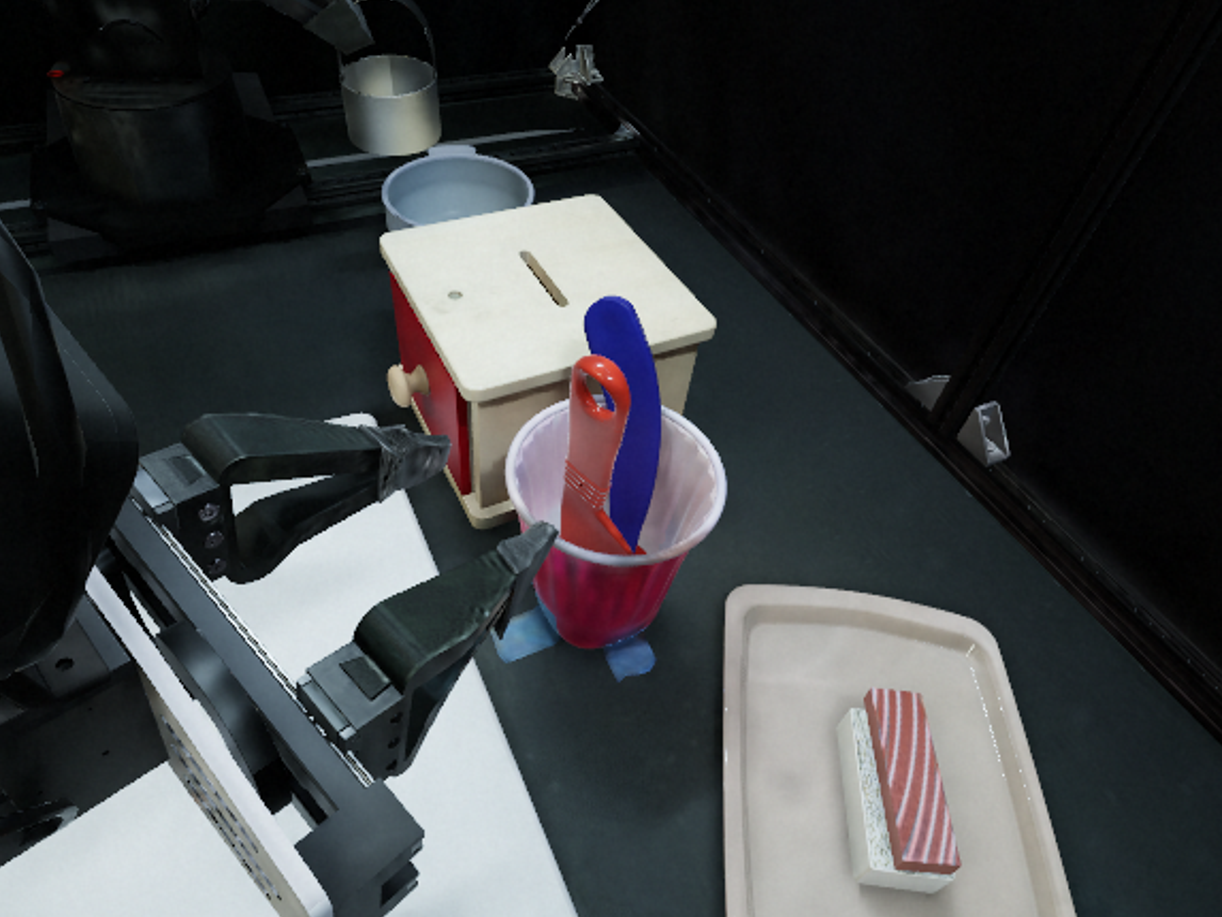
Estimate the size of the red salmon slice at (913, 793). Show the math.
Real size ≈ 7.8 cm
Edges: (895, 691), (928, 871)
Size in the image = √((928 − 895)² + (871 − 691)²) = 183 px
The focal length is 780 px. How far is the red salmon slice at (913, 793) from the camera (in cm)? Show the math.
Depth = focal length × real size / size in the image = 780 × 7.8 / 183 = 33.2 cm
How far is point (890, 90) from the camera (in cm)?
50.9
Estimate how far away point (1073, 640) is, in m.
0.443
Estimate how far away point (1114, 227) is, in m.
0.406
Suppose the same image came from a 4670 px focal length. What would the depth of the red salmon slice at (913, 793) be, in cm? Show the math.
Depth = focal length × real size / size in the image = 4670 × 7.8 / 183 = 199.0 cm
